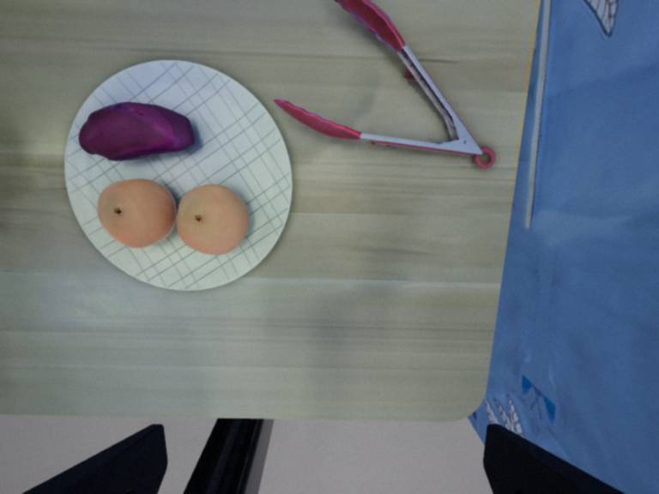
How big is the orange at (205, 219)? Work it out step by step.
Real span ≈ 7.1 cm
Edges: (176, 219), (249, 219)
Span in pixels = 249 - 176 = 73 px
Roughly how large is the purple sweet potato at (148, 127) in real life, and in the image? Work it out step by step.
Real span ≈ 11.3 cm
Edges: (78, 138), (190, 122)
Span in pixels = √((190 - 78)² + (138 - 122)²) = 113 px
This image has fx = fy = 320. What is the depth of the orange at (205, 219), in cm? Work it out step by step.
Distance = focal length · real span / span in pixels = 320 · 7.1 / 73 = 31.1 cm
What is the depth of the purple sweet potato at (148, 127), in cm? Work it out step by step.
Distance = focal length · real span / span in pixels = 320 · 11.3 / 113 = 32.0 cm
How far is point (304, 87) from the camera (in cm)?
35.3
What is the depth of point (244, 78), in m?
0.350
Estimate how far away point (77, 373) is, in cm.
41.4
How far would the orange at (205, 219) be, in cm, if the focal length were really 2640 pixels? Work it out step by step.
Distance = focal length · real span / span in pixels = 2640 · 7.1 / 73 = 256.8 cm
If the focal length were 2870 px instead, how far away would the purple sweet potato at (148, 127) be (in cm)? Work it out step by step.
Distance = focal length · real span / span in pixels = 2870 · 11.3 / 113 = 287.0 cm
